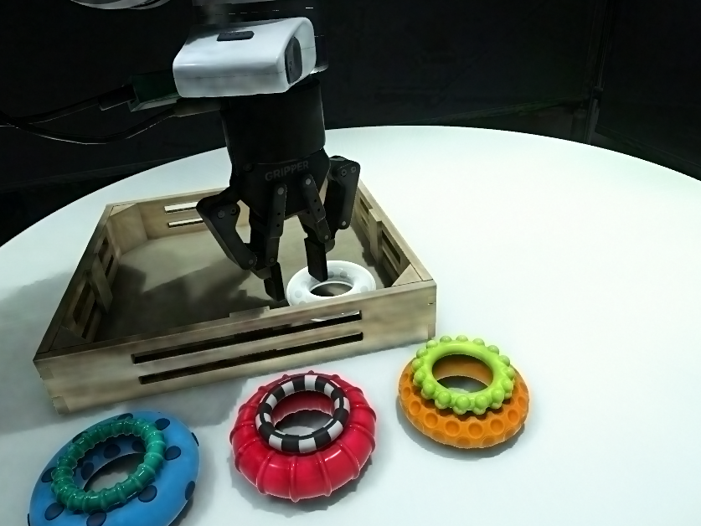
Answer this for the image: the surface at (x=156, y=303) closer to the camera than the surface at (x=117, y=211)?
Yep.
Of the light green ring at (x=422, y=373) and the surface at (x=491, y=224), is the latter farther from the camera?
Yep.
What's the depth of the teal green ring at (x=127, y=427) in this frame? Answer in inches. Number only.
12.6
